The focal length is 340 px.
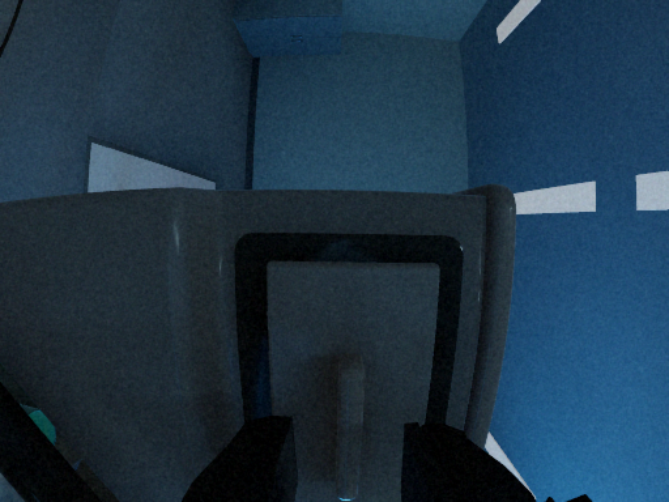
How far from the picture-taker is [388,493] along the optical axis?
0.328 feet

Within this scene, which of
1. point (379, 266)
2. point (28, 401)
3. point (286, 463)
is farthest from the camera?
point (28, 401)

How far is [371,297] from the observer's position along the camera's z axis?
0.09 m

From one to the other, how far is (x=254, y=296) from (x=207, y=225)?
25mm

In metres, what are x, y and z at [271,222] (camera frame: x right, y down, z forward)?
(-0.019, -0.008, 0.100)

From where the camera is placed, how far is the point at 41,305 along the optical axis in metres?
0.08

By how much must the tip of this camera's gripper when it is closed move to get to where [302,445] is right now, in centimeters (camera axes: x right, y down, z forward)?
(-1.4, 0.8, 1.5)

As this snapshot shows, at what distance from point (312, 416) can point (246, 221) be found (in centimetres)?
6.4

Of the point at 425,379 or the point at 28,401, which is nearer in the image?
the point at 425,379

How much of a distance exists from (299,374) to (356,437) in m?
0.03

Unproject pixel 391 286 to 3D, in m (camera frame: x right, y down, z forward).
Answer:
(0.016, 0.010, 0.094)

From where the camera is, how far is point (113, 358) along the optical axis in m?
0.09

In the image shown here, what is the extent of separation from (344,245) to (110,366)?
84 mm

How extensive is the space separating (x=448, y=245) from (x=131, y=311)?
96 mm

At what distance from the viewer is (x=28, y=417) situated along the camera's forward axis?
87 mm

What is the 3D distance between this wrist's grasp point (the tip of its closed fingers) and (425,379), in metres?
0.03

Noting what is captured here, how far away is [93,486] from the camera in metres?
0.23

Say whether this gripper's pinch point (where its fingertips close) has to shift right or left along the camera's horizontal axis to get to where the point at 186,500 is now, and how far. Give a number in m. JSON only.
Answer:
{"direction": "left", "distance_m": 0.030}

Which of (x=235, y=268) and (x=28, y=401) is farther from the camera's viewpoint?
(x=28, y=401)

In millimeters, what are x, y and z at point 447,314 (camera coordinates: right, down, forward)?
(35, 20, 99)

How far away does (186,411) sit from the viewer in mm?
87

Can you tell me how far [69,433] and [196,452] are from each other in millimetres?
59

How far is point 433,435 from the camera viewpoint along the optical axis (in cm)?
7.3

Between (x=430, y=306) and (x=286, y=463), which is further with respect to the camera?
(x=430, y=306)

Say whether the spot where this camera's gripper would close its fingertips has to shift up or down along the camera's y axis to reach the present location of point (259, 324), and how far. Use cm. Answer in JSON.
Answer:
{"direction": "up", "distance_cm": 3.3}

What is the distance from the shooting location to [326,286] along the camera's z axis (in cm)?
9.4

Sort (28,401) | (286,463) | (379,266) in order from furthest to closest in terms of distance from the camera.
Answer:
(28,401), (379,266), (286,463)
